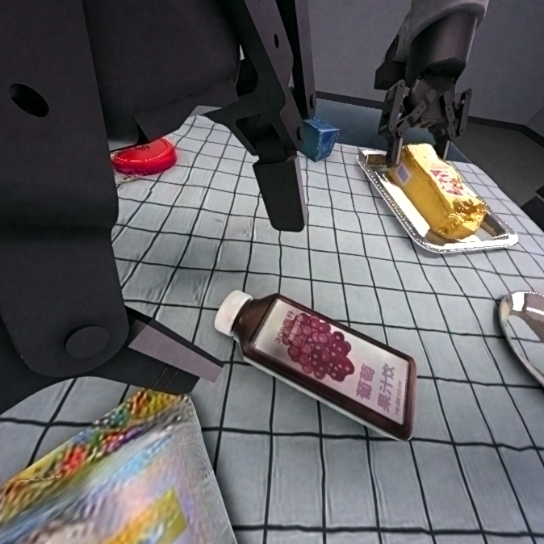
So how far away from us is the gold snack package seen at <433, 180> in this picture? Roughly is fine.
27 centimetres

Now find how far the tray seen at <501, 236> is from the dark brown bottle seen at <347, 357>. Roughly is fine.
34 centimetres

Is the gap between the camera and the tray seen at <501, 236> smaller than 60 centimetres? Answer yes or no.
yes

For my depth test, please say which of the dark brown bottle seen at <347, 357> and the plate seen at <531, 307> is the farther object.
the plate

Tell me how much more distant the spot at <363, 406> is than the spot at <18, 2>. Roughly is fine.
9 centimetres

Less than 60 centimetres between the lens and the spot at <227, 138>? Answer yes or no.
yes

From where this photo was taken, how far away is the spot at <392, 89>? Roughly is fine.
28 centimetres

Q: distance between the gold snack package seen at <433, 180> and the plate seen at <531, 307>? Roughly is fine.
20 centimetres

